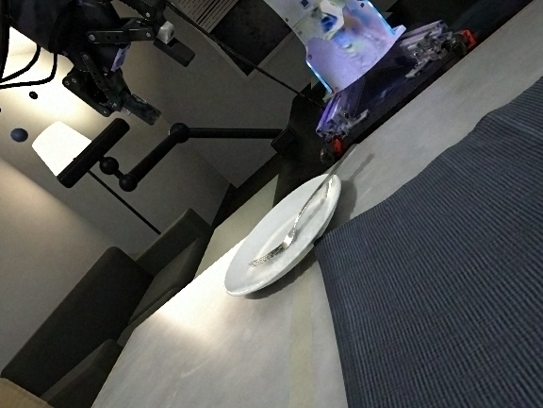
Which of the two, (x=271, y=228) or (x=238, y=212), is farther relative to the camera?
(x=238, y=212)

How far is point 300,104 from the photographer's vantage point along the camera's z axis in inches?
61.19

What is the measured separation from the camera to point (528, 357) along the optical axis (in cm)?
20.2

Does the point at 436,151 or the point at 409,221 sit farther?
the point at 436,151

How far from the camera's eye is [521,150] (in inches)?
12.62

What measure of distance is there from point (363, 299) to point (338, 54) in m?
0.528

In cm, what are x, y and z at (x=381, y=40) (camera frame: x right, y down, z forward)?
(19.0, -28.2, 73.0)

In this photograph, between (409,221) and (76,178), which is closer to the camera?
(409,221)

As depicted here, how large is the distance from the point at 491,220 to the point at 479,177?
0.193ft

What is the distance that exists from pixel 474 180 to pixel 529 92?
110 mm

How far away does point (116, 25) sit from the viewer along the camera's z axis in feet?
1.331

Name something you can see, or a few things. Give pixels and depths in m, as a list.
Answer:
- fork (268, 257): 0.514 m

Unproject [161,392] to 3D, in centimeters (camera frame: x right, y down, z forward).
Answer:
(-13.1, 22.5, 50.1)

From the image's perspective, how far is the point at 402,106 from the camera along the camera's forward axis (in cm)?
68.0

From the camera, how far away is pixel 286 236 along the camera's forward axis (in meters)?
0.545

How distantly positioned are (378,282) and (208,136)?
2.841 feet

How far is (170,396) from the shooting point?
47.6 centimetres

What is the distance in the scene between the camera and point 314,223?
1.665ft
